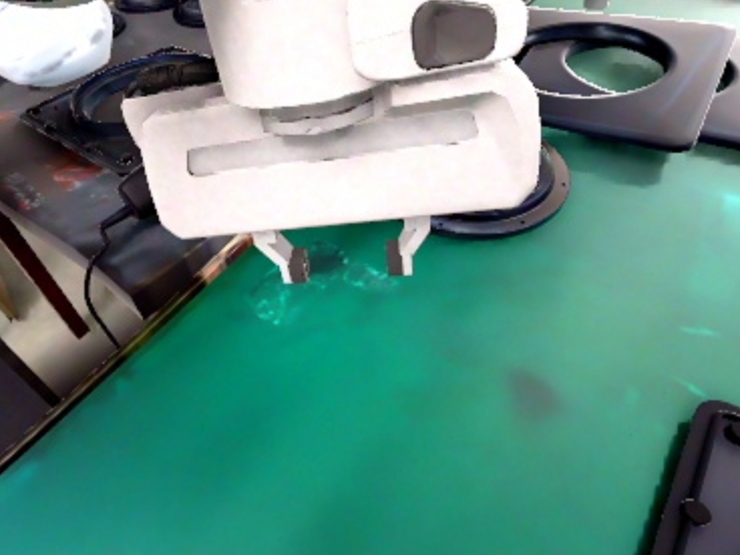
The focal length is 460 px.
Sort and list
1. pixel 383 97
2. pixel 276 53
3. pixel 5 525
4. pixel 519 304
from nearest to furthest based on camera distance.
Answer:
pixel 276 53
pixel 383 97
pixel 5 525
pixel 519 304

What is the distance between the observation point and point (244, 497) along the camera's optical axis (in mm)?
291

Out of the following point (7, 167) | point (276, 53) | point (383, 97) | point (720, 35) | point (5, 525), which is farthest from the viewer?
point (720, 35)

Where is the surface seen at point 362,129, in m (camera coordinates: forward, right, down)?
(0.217, -0.006, -0.070)

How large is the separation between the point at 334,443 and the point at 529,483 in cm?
12.5

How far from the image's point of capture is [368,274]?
1.379 feet

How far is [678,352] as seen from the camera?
1.255 ft

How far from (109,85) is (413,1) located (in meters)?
0.625

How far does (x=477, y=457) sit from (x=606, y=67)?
23.49 inches

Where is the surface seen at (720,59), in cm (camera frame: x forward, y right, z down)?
(57.7, 38.1, -24.5)

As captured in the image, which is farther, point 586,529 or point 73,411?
point 73,411

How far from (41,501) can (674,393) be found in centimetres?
44.2

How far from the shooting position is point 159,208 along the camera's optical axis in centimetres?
23.8

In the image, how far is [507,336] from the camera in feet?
1.259

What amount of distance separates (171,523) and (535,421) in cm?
25.2

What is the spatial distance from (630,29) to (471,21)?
58.0cm

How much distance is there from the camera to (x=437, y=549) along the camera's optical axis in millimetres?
283

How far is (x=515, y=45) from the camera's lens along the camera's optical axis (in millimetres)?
182

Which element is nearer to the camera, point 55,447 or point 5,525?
point 5,525

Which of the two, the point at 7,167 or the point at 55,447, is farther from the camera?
the point at 7,167

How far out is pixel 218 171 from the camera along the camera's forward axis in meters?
0.228

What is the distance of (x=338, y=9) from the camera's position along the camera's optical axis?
6.43 inches

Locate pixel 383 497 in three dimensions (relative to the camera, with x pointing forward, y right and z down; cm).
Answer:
(29.9, 0.4, 14.0)
